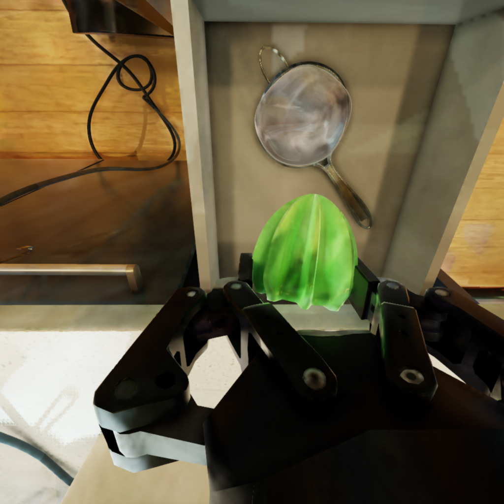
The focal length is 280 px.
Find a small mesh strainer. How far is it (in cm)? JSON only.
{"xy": [301, 133], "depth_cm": 26.1}
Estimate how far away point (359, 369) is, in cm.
8.2
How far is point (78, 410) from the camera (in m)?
0.30
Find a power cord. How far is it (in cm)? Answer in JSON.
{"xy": [11, 197], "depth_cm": 35.8}
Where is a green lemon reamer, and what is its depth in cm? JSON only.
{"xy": [309, 258], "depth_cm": 12.4}
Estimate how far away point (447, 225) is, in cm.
27.8
